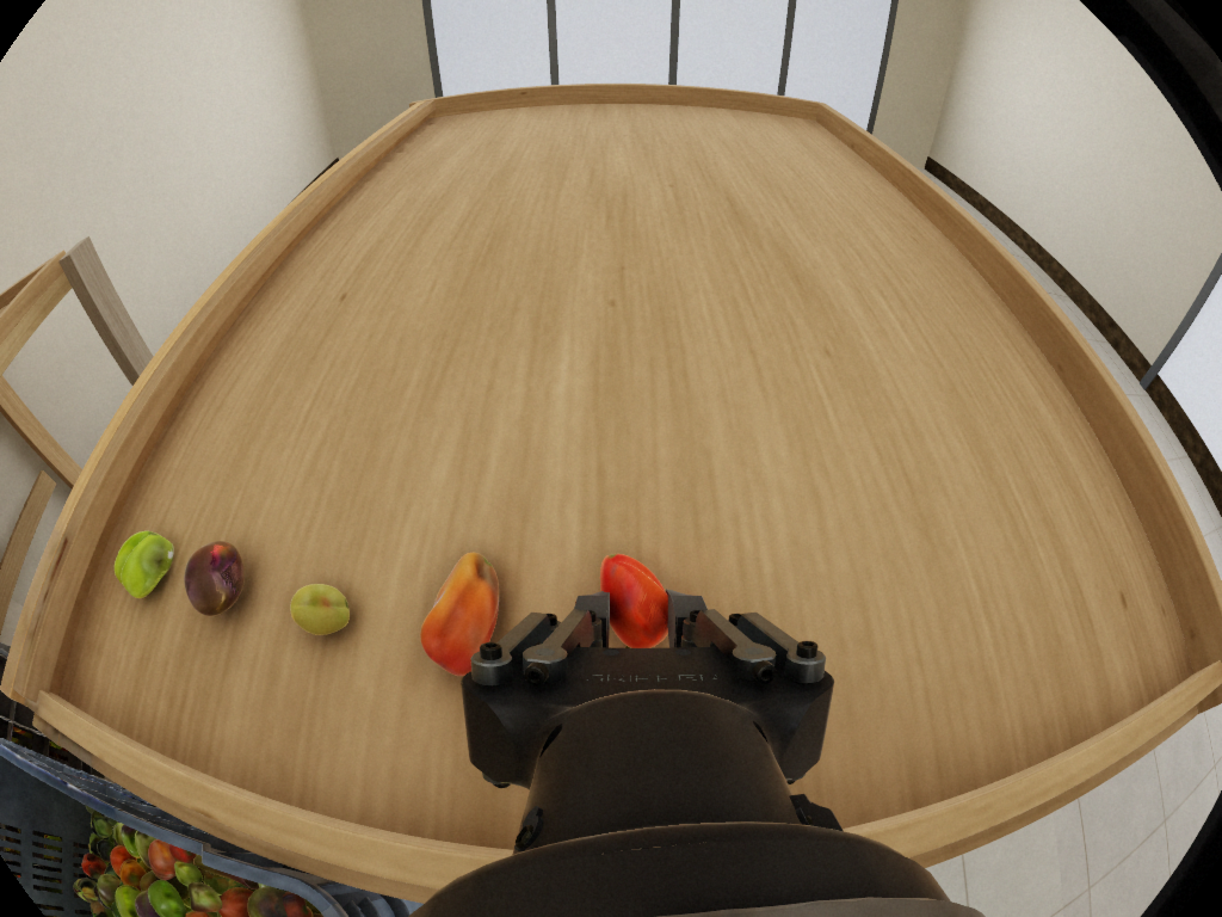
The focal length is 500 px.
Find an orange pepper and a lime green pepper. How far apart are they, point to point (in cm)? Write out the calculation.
Orange pepper: at (451, 615), depth ≈ 20.9 cm
Lime green pepper: at (150, 562), depth ≈ 22.7 cm
Gap across the image ≈ 23.2 cm
Depth gap = 22.7 - 20.9 = 1.8 cm
Distance = √(gap across the image² + depth gap²) = √(23.2² + 1.8²) = 23.3 cm
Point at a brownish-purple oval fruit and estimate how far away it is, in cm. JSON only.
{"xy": [211, 571], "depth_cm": 21.0}
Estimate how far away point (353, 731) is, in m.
0.198
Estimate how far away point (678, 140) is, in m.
0.700
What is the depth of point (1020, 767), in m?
0.170
